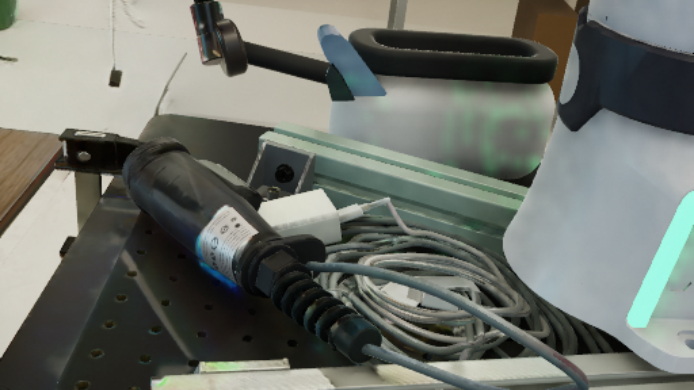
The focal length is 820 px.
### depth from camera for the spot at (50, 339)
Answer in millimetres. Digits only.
451

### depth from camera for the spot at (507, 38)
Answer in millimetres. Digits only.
684

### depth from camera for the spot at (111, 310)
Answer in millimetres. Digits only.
460

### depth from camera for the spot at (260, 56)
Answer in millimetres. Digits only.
769

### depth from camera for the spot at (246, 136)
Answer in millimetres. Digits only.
725

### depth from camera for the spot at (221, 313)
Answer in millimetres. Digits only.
469

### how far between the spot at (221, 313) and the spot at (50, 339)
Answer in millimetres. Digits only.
93

